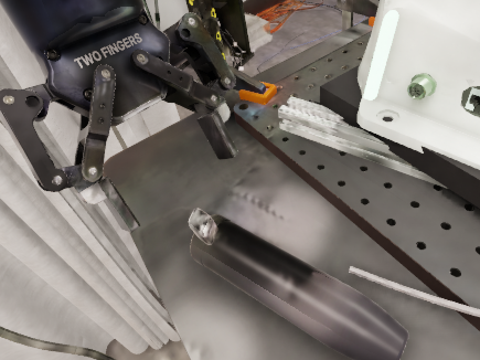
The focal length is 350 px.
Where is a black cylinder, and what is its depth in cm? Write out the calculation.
Pixel: (322, 298)
Edge pixels: (189, 226), (402, 354)
Size in the image = sqrt((402 - 189)^2 + (354 - 226)^2) = 249 px
Actual size: about 14.5 cm
Depth = focal length * actual size / size in the image = 350 * 14.5 / 249 = 20.4 cm
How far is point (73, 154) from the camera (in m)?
0.598
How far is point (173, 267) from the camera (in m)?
0.290
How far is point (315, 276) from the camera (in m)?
0.222
